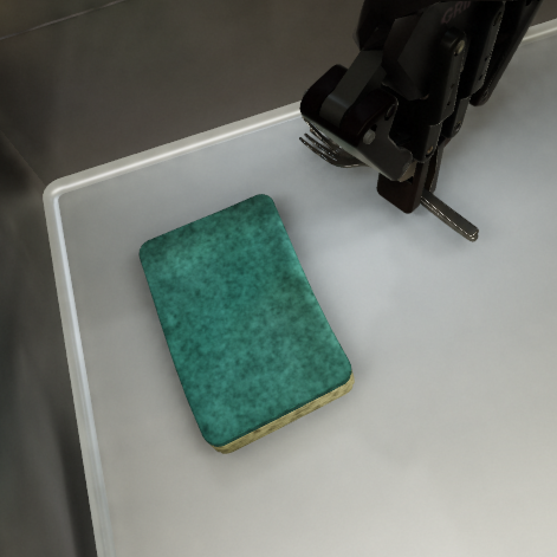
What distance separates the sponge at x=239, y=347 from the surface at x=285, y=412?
Around 3.6 centimetres

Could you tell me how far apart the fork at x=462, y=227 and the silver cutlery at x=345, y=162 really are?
Around 6.6 centimetres

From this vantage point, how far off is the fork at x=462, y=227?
Around 35.0 centimetres

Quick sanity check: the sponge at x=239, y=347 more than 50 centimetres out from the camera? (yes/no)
No

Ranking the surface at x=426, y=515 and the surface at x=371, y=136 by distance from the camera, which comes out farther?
The surface at x=426, y=515

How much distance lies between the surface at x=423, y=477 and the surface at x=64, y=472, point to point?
Around 15.0 centimetres

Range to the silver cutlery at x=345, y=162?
Around 37.7 centimetres

